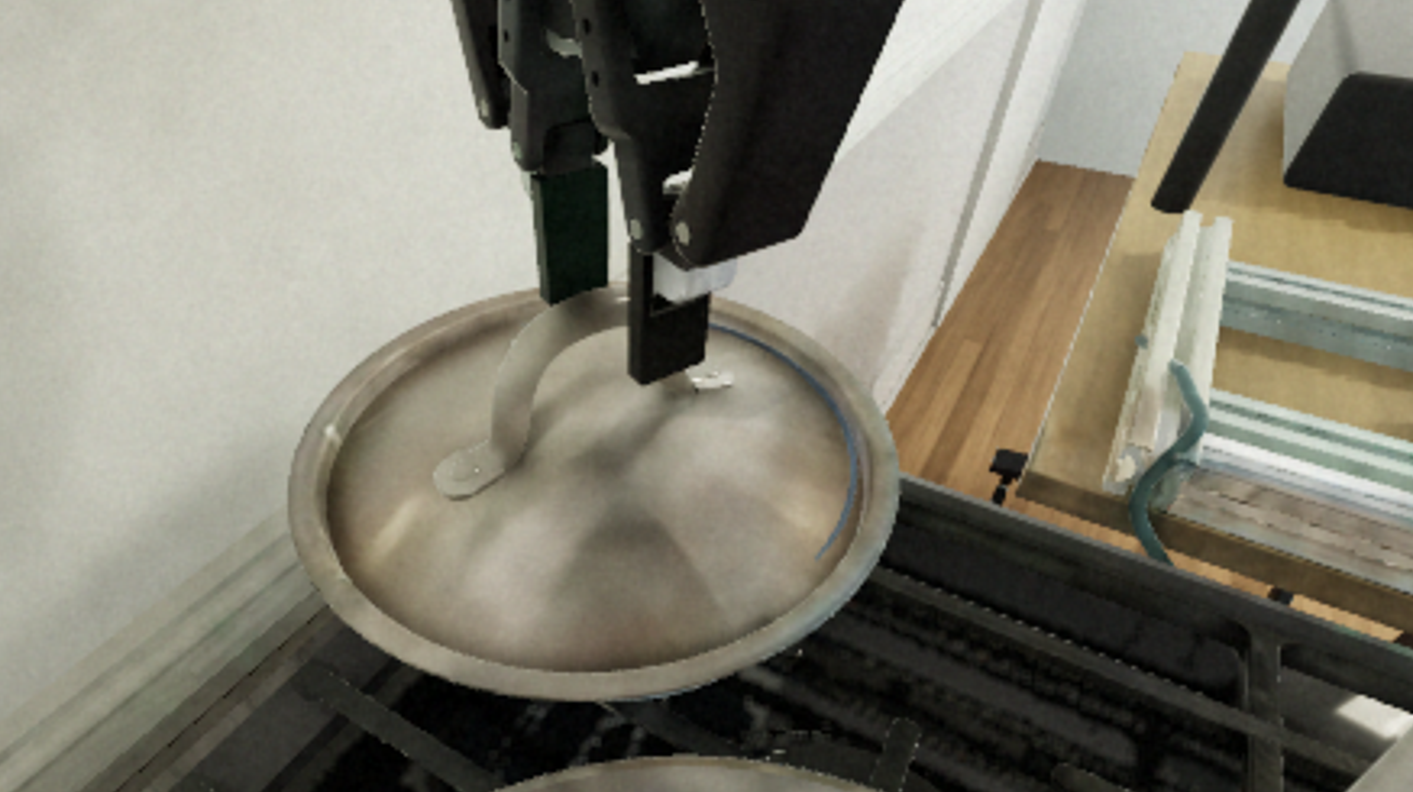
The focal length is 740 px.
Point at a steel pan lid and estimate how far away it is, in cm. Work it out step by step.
Pixel: (522, 480)
Endpoints: (288, 491), (898, 491)
Size in pixels = 898 − 288 = 610 px
True size ≈ 18.8 cm
Distance = focal length × true size / size in pixels = 740 × 18.8 / 610 = 22.8 cm
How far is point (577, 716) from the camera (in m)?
0.31
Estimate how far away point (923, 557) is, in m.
0.36
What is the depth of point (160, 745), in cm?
31.7
